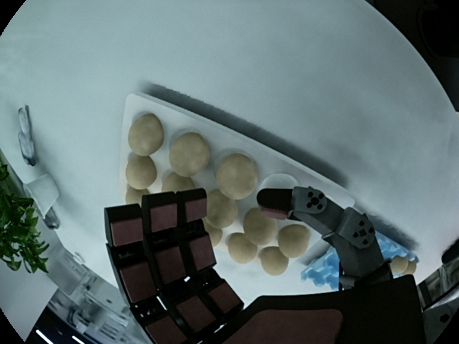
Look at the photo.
What width must the gripper clear to close on the brown egg at (x=242, y=172) in cm? Round it. Format: JSON
=> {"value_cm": 4}
The green potted plant at (x=46, y=187) vs the brown egg at (x=242, y=172), which is nearer the lens? Format: JSON
=> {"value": "brown egg"}
